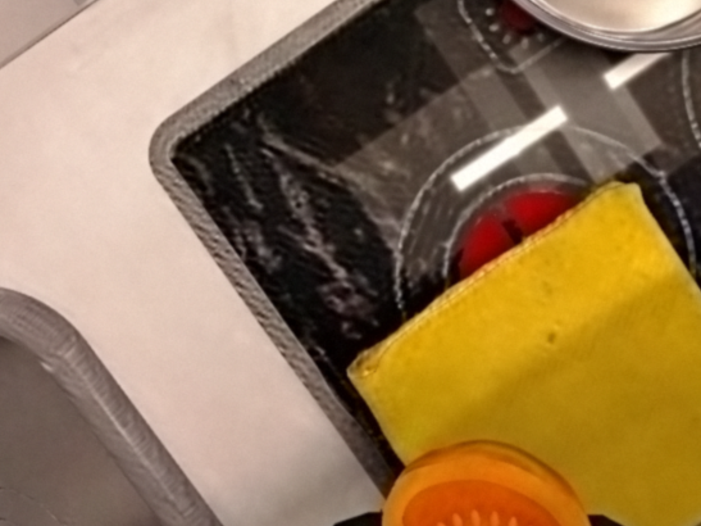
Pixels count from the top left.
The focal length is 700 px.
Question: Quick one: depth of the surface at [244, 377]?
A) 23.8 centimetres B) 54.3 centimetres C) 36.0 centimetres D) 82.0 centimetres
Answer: A) 23.8 centimetres

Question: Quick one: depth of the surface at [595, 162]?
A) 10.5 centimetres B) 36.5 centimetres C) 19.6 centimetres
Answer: C) 19.6 centimetres

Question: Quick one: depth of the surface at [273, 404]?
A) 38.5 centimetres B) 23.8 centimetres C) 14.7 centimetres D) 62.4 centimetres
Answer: B) 23.8 centimetres

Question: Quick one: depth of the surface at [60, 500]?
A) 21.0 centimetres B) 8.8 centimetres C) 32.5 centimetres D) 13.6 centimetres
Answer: C) 32.5 centimetres

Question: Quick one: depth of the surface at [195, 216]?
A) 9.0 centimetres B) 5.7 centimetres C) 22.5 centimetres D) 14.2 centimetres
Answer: C) 22.5 centimetres

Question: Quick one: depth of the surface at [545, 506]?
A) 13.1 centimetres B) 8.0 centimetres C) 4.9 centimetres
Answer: A) 13.1 centimetres

